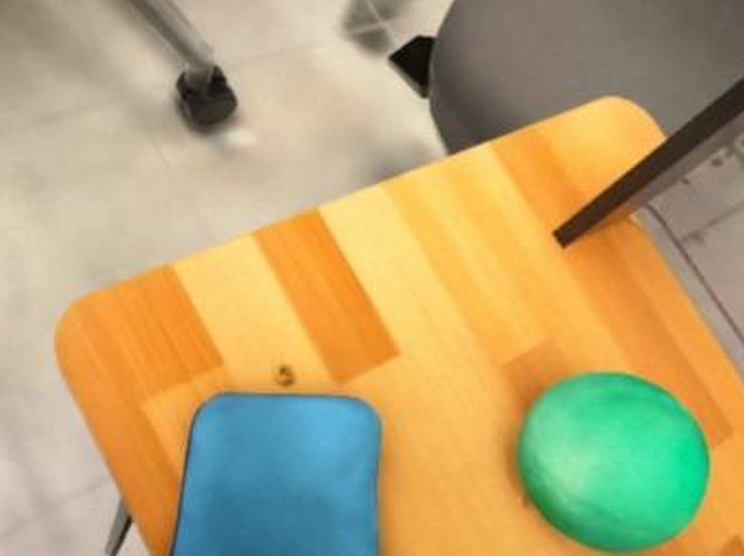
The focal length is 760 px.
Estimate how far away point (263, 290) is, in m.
0.275
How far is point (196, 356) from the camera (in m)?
0.257
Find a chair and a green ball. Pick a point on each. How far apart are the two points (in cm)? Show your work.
Chair: at (172, 26), depth ~ 84.3 cm
Green ball: at (642, 460), depth ~ 23.4 cm
Offset across the image ~ 47.1 cm
Depth offset = 84.3 - 23.4 = 60.9 cm
Distance = sqrt(offset across the image**2 + depth offset**2) = sqrt(47.1**2 + 60.9**2) = 77.0 cm
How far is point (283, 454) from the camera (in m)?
0.251
